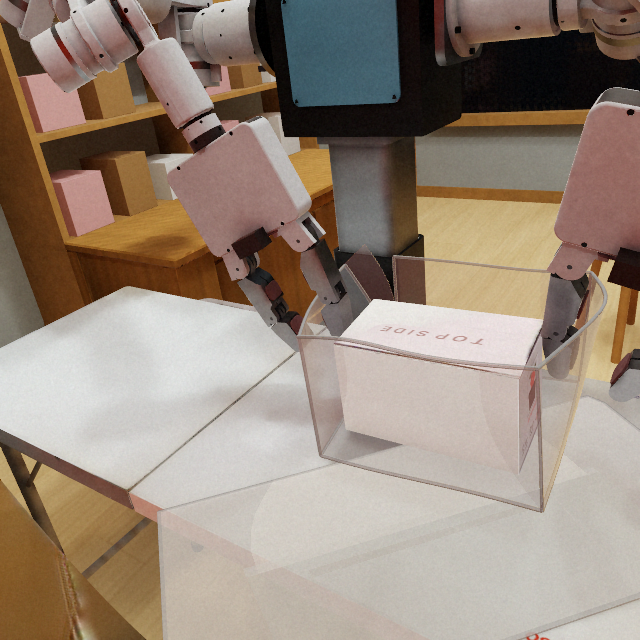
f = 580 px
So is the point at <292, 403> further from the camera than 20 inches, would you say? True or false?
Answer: True.
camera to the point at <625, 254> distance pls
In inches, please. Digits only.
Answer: 19.3
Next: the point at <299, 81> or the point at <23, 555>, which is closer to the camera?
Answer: point at <23, 555>
